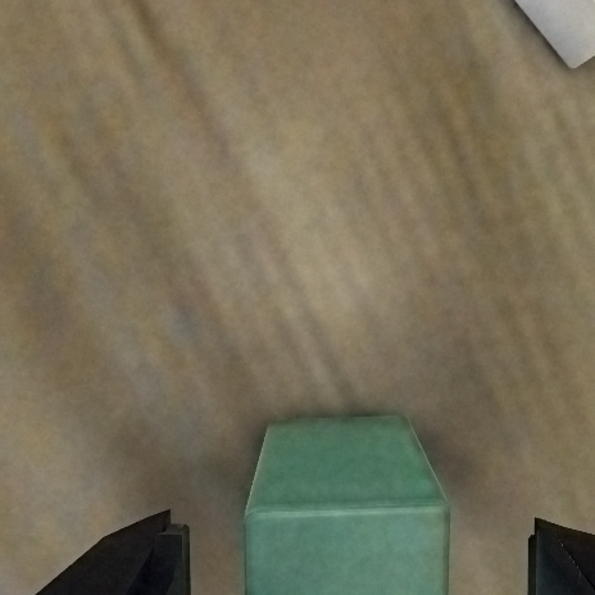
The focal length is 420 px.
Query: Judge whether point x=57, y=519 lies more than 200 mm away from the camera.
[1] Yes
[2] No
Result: [2] No
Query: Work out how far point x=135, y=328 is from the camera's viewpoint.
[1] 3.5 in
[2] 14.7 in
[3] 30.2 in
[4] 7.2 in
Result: [1] 3.5 in
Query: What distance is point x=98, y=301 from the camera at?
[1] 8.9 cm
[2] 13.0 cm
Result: [1] 8.9 cm
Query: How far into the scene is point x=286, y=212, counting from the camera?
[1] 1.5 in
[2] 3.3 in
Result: [2] 3.3 in
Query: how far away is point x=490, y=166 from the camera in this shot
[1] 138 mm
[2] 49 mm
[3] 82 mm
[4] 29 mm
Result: [3] 82 mm
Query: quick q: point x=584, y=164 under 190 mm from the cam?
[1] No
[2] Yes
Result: [2] Yes
